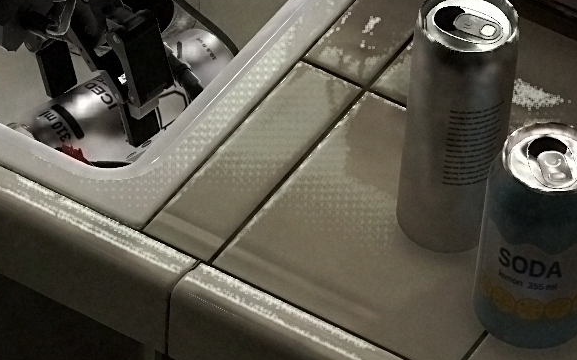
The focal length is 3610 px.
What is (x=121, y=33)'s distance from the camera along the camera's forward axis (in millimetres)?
2228

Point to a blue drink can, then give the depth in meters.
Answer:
(530,264), 1.930 meters

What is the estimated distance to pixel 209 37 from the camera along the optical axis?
7.761 feet

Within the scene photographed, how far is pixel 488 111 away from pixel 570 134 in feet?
0.156

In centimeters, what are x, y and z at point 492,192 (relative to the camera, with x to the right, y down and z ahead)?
(10.9, 0.7, 192.3)

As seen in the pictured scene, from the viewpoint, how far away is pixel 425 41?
1934mm

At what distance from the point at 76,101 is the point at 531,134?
460mm

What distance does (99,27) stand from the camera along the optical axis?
2.251m

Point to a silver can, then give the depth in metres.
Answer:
(448, 209), 2.001 metres

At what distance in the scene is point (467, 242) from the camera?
202.2cm

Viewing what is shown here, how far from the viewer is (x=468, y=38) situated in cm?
193.5

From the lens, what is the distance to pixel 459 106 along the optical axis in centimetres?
194.6

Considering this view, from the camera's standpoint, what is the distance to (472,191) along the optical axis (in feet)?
6.540

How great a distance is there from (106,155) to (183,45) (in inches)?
3.81

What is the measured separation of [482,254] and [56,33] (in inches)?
12.34

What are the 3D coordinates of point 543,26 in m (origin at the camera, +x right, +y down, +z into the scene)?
(0.153, -0.092, 2.174)
